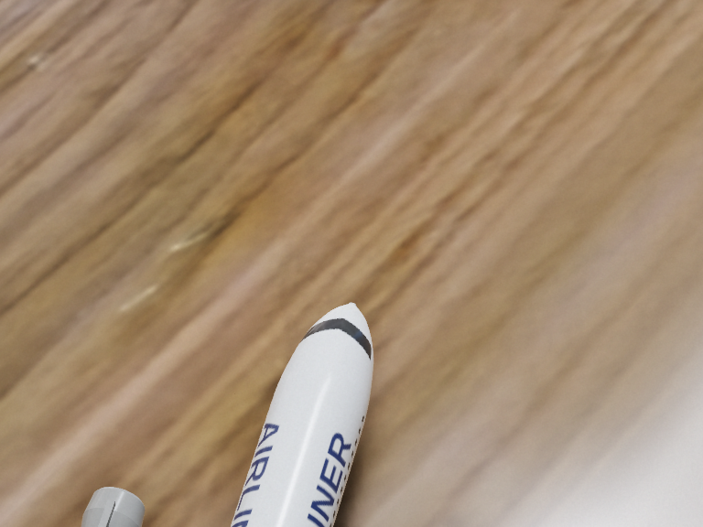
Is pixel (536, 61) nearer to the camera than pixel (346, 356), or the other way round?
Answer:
Pixel (346, 356) is nearer the lens.
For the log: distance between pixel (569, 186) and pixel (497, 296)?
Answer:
Around 2.8 cm, point to point.
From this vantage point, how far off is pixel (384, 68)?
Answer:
Close to 49.7 cm.
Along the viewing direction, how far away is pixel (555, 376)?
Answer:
Approximately 45.8 cm.
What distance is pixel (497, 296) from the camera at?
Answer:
Close to 46.7 cm.
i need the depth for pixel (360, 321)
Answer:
Roughly 44.1 cm.
